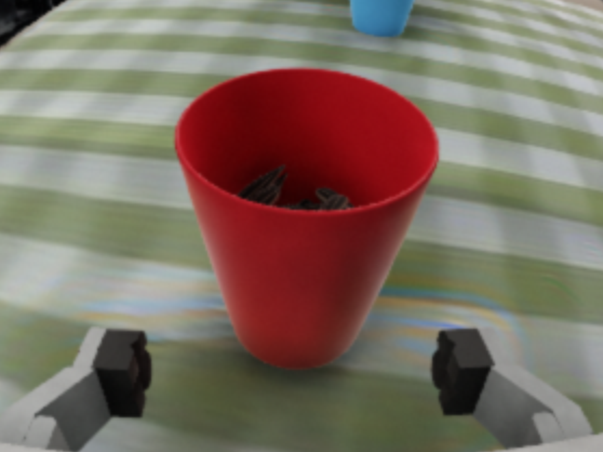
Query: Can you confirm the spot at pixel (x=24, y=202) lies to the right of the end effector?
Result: No.
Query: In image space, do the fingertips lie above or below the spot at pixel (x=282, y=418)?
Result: Above.
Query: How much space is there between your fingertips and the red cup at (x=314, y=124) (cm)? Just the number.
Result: 7.1
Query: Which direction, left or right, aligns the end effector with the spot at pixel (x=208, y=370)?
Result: left
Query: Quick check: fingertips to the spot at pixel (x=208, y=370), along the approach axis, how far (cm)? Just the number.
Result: 2.2
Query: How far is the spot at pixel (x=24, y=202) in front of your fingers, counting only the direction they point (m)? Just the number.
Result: 0.107
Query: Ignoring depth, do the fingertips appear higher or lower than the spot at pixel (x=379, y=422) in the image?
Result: Higher.
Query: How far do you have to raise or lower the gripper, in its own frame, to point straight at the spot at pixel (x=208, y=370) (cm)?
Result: 3.2 down
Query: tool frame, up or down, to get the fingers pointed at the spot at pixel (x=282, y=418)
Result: down
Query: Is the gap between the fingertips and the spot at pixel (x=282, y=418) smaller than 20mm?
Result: No.
